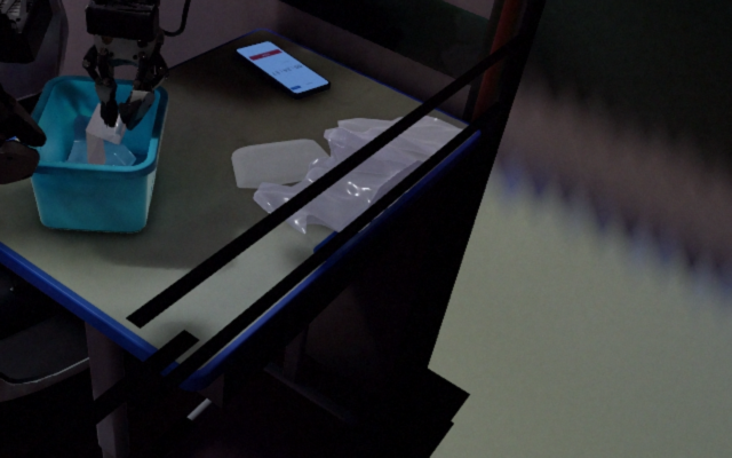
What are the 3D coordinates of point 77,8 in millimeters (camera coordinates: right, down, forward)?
(-618, -471, 1611)

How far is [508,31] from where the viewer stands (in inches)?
42.64

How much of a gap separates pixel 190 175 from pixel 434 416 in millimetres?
938

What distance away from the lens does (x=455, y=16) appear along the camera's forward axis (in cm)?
113.1

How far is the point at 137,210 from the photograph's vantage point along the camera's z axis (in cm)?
85.8

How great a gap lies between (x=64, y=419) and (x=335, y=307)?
57.4 cm

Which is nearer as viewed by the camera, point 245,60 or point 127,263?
point 127,263

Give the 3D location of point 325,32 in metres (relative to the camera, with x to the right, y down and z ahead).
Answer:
(-0.069, -0.333, 1.279)

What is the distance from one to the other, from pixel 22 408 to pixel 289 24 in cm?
81.1

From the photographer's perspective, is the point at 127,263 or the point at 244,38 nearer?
the point at 127,263

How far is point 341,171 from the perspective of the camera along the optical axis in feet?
2.498

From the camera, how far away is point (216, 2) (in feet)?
4.534

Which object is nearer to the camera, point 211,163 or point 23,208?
point 23,208

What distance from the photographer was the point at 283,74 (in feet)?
3.937

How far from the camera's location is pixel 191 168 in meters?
0.993

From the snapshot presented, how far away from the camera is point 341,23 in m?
1.252

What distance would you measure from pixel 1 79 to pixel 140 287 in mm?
475
